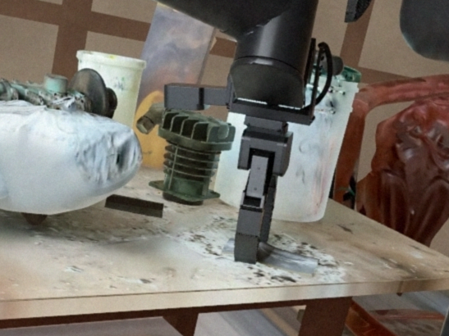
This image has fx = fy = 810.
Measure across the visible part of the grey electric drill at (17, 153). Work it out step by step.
Actual size ≈ 12.2 cm
Edge pixels: (14, 100), (21, 215)
Size in pixels = sqrt((21 - 14)^2 + (215 - 100)^2) = 115 px
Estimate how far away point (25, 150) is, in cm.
75.1
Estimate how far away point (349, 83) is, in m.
1.177
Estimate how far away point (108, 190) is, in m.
0.777
